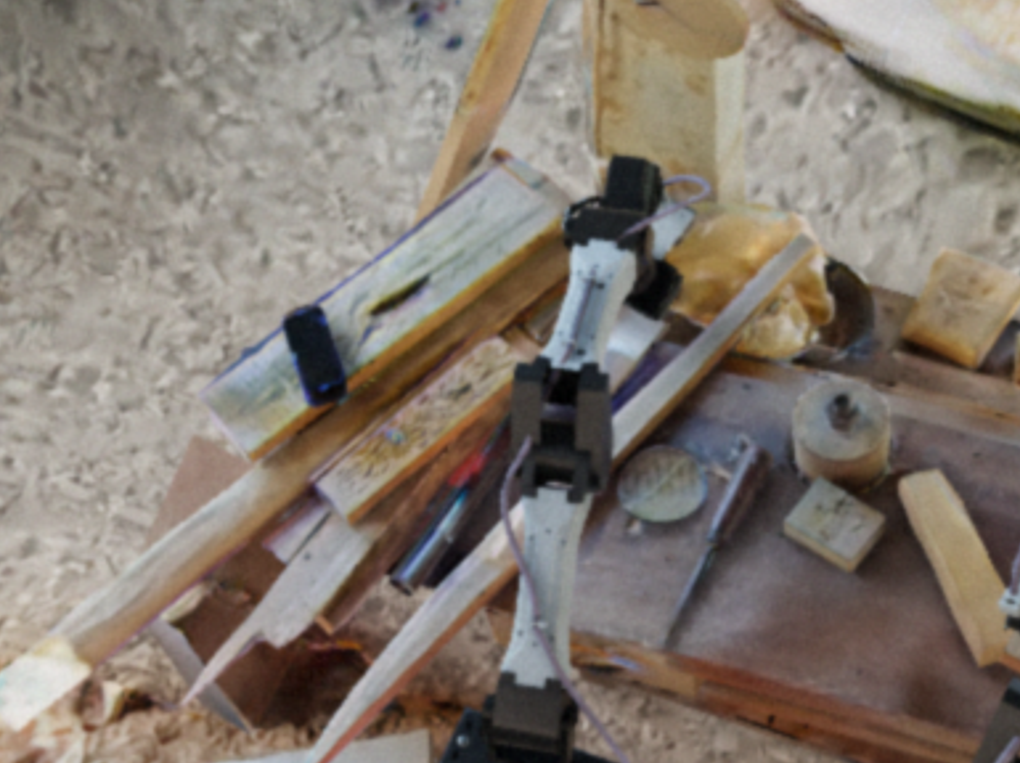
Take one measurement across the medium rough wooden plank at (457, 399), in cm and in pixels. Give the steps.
Physical size ≈ 31.1 cm
Opposite edges: (329, 505), (535, 335)
Size in pixels = √((535 - 329)² + (505 - 335)²) = 267 px
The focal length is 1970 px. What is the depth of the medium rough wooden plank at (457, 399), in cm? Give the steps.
Depth = focal length × physical size / size in pixels = 1970 × 31.1 / 267 = 229.5 cm
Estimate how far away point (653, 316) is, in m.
2.204
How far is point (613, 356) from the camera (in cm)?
225.8
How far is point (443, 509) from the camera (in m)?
2.172
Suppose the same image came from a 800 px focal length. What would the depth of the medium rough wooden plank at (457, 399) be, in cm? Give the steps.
Depth = focal length × physical size / size in pixels = 800 × 31.1 / 267 = 93.2 cm
